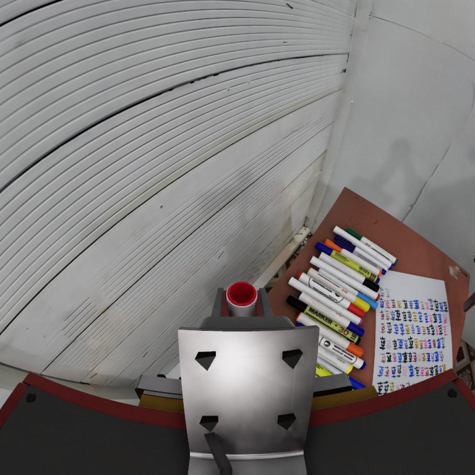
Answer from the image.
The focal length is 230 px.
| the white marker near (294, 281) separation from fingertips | 28.0 cm |
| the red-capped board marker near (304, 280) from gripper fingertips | 28.8 cm |
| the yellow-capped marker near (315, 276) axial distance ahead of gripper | 24.0 cm |
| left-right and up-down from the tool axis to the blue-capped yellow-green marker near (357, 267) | right 22.8 cm / down 10.4 cm |
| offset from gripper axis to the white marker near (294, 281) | right 9.7 cm / down 11.9 cm |
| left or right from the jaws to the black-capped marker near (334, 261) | right |
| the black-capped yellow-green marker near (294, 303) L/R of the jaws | right |
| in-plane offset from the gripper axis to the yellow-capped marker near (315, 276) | right 13.8 cm / down 11.4 cm |
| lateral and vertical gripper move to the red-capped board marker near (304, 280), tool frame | right 11.7 cm / down 11.8 cm |
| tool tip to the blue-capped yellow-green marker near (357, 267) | 35.4 cm |
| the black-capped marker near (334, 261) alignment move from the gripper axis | right 18.1 cm / down 9.6 cm |
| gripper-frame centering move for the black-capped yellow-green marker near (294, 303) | right 9.3 cm / down 14.2 cm |
